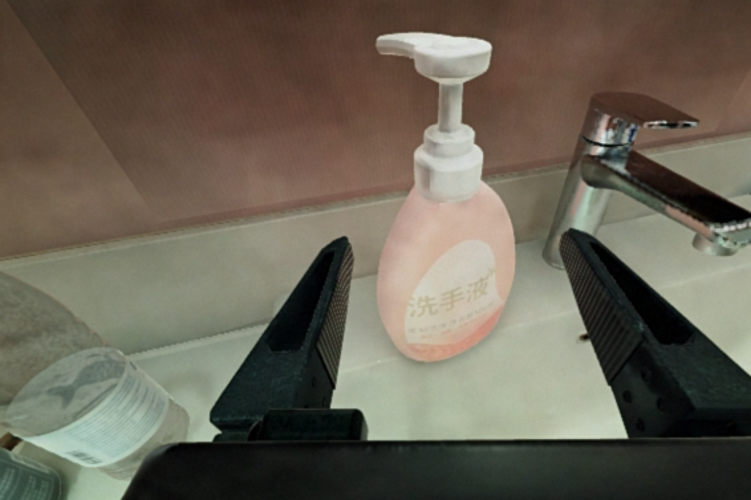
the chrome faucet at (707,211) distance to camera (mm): 189
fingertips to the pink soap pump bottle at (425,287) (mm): 79
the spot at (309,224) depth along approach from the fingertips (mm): 157
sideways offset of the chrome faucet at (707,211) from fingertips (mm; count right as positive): 153
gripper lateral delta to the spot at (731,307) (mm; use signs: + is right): 310
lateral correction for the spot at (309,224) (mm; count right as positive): -115
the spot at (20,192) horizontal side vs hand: left
